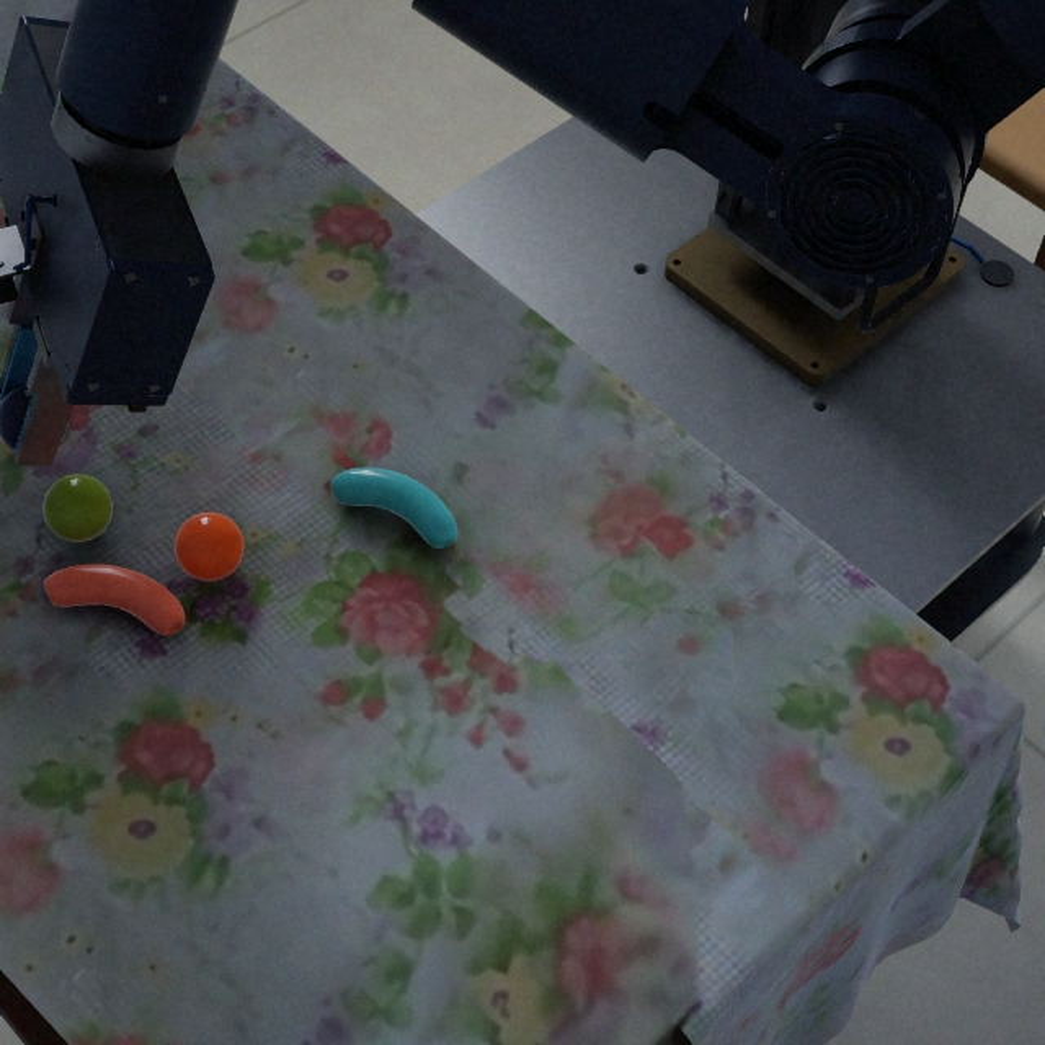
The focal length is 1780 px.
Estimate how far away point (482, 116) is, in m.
2.163
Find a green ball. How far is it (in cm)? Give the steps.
Location: (77, 510)
Edges: (53, 532), (102, 483)
Size in the image = sqrt((102 - 53)**2 + (532 - 483)**2) = 69 px
Actual size ~ 3.3 cm
Distance = focal length * actual size / size in the image = 1780 * 3.3 / 69 = 85.1 cm
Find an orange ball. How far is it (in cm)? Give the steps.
Location: (209, 538)
Edges: (175, 546), (243, 546)
Size in the image = 243 - 175 = 68 px
Actual size ~ 3.2 cm
Distance = focal length * actual size / size in the image = 1780 * 3.2 / 68 = 83.8 cm
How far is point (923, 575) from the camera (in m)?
1.288
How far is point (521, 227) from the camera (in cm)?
148.4
